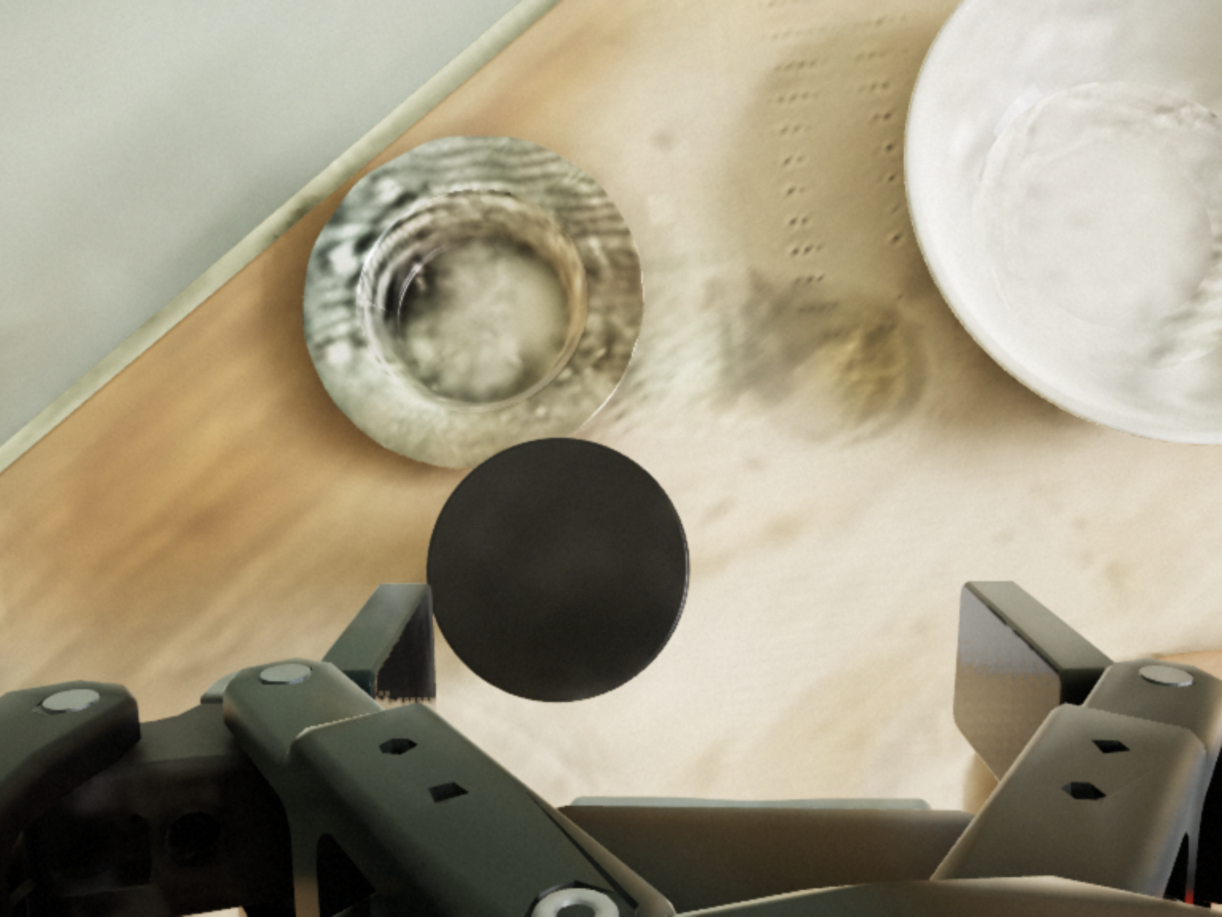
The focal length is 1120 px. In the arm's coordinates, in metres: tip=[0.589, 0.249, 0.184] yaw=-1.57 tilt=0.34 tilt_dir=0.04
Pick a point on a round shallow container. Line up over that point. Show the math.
Round shallow container: pixel (527, 335)
Spot straight below the gripper: (666, 637)
Offset right in the picture ≈ -0.040 m
Offset up in the picture ≈ 0.088 m
Picture right, in the arm's axes = (cos(yaw), sin(yaw)) = (cos(-1.57), sin(-1.57)) = (0.001, -1.000)
Picture up, in the arm's axes = (-sin(yaw), cos(yaw)) = (1.000, 0.001)
Move = offset right * picture right + offset up * picture up = -0.040 * (0.001, -1.000) + 0.088 * (1.000, 0.001) = (0.088, 0.040) m
Target = tip + move = (0.589, 0.249) + (0.088, 0.040) = (0.677, 0.289) m
Distance to move = sqrt(0.088^2 + 0.040^2) = 0.097 m
Lined up already (within 0.02 m)? 0.097 >= 0.02, so no
